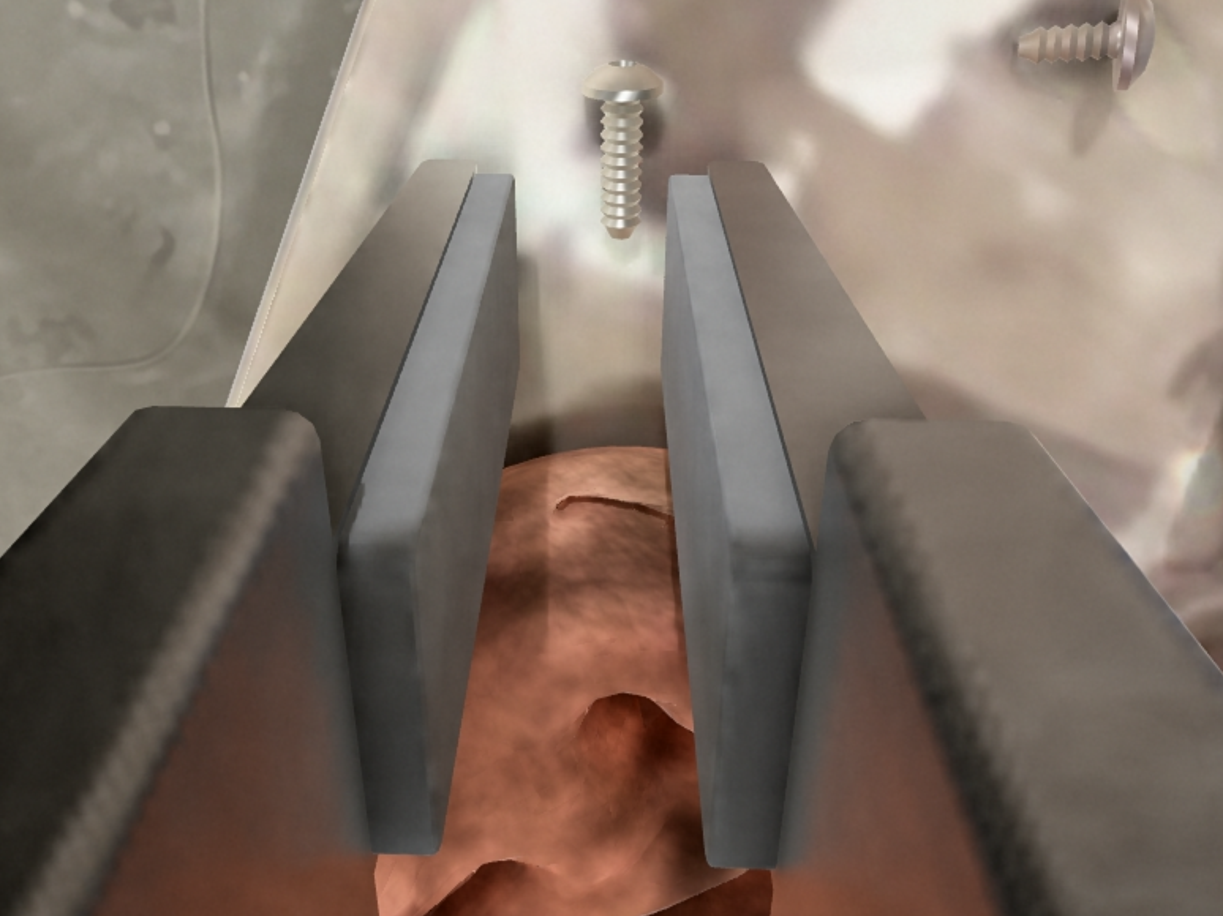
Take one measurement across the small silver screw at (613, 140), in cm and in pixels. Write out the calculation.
Real span ~ 1.3 cm
Endpoints: (601, 211), (627, 60)
Span in pixels = sqrt((627 - 601)**2 + (211 - 60)**2) = 153 px
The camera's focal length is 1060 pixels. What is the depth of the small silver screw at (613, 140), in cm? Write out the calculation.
Distance = focal length * real span / span in pixels = 1060 * 1.3 / 153 = 9.0 cm
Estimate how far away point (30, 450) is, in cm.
101.0
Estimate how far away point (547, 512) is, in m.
0.096
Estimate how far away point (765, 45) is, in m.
0.091
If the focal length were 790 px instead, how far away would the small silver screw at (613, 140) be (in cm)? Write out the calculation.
Distance = focal length * real span / span in pixels = 790 * 1.3 / 153 = 6.7 cm
